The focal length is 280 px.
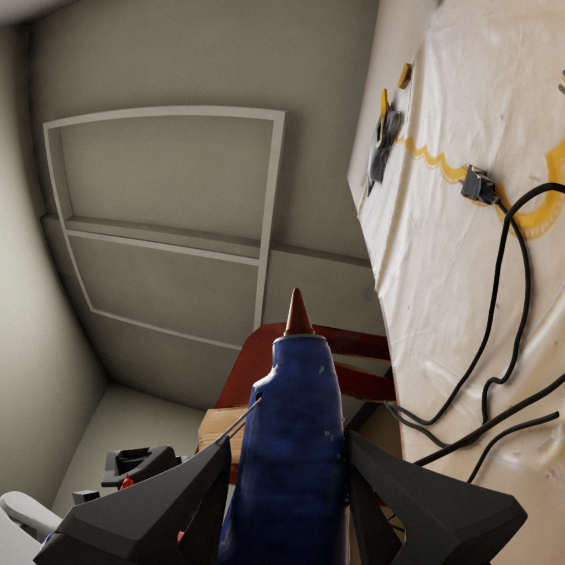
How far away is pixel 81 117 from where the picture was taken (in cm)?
99.0

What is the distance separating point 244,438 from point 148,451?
159mm

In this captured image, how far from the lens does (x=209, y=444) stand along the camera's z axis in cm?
8.7

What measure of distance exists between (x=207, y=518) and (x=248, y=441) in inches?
1.37

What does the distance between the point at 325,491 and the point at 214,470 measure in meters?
0.040

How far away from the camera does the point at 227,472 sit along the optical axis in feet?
0.298

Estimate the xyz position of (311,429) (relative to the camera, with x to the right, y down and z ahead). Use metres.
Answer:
(0.011, 0.053, 0.091)

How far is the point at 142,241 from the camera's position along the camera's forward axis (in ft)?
4.660

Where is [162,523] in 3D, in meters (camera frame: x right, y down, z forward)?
(-0.025, 0.049, 0.038)

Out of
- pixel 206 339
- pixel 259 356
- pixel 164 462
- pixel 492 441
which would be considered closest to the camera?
pixel 492 441

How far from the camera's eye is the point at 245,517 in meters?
0.075

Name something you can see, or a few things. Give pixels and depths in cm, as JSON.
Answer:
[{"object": "blue hot glue gun", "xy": [293, 461], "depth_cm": 8.5}, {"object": "black power cord", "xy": [435, 457], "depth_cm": 9.8}, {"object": "dark grey rag", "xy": [377, 153], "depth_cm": 52.0}]

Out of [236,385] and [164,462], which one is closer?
[164,462]

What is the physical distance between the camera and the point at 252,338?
70.0cm

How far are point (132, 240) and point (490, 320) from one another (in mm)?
1636

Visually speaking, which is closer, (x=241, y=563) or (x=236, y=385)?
(x=241, y=563)

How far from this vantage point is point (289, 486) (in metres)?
0.080

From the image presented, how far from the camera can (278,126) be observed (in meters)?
0.995
